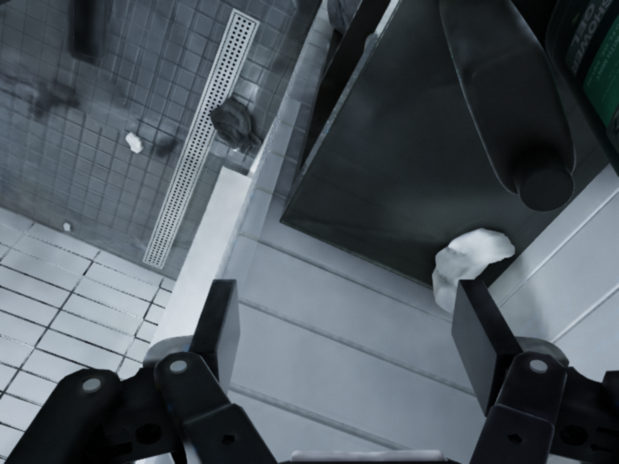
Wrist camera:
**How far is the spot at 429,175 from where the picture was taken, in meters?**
Approx. 0.438 meters

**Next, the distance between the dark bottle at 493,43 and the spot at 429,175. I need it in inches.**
Approx. 7.7 inches

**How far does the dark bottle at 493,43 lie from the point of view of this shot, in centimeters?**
Approx. 24.7 centimeters

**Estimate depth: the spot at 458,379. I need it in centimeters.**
Approx. 44.1 centimeters

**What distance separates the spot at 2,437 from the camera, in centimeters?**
Approx. 126.5 centimeters

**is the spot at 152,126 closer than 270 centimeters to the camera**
Yes

